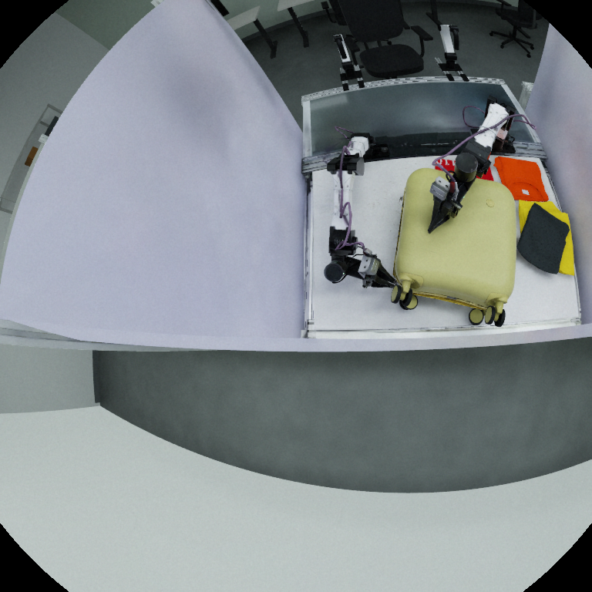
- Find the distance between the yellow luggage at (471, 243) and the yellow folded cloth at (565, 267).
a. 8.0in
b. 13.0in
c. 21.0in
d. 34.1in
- c.
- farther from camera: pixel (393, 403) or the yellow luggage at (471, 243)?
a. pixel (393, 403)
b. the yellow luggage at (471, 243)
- a.
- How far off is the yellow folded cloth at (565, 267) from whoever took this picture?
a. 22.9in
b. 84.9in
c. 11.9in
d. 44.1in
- a.
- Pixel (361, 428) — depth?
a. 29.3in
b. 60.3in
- b.
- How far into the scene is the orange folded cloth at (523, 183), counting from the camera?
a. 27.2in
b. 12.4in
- a.
